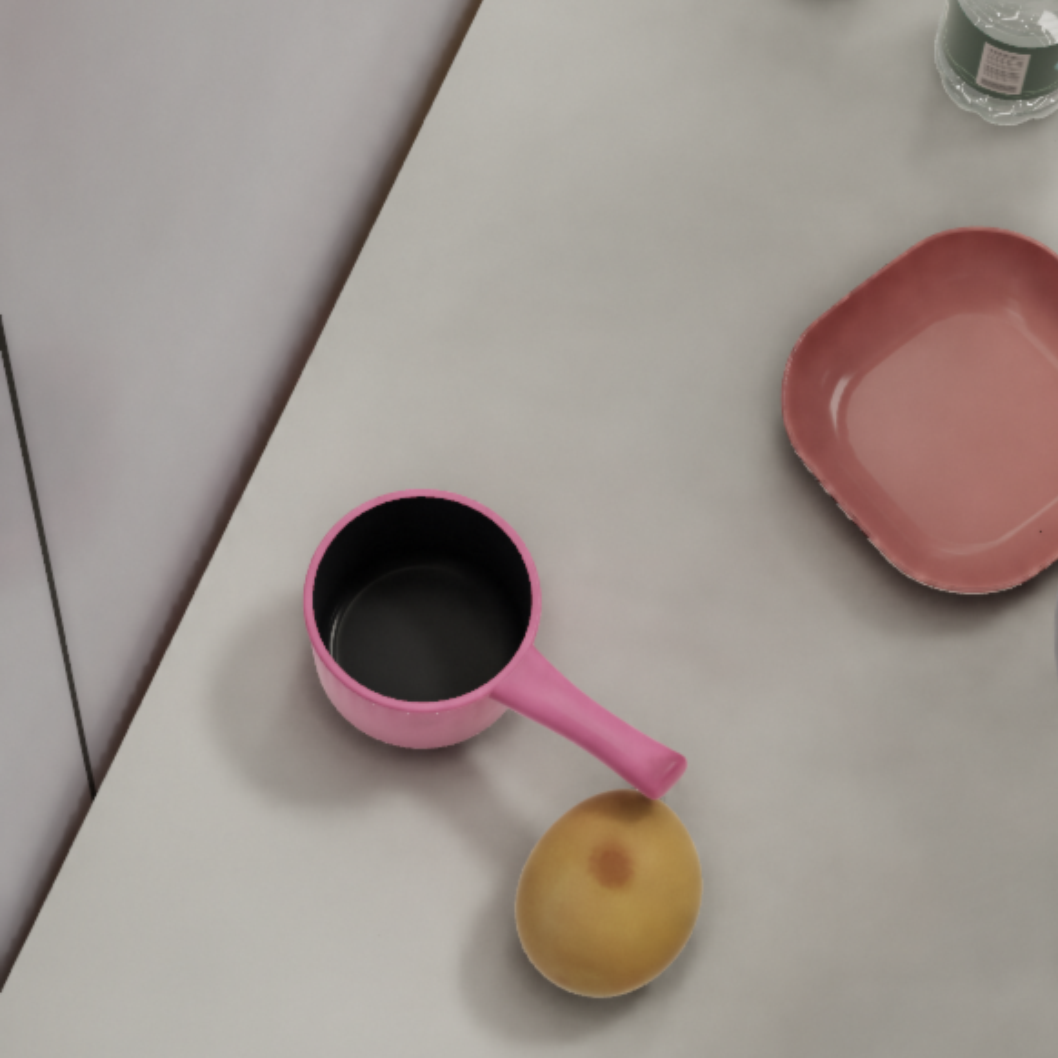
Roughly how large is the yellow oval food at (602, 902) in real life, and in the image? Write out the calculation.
True span ≈ 7.4 cm
Endpoints: (537, 968), (682, 823)
Span in pixels = √((682 − 537)² + (968 − 823)²) = 205 px
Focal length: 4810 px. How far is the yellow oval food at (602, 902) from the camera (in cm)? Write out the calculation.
Distance = focal length × true span ÷ span in pixels = 4810 × 7.4 ÷ 205 = 173.6 cm
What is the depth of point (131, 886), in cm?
175.6
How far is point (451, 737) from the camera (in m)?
1.765
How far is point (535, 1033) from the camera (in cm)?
174.4
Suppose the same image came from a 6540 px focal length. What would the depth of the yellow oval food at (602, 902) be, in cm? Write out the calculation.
Distance = focal length × true span ÷ span in pixels = 6540 × 7.4 ÷ 205 = 236.1 cm
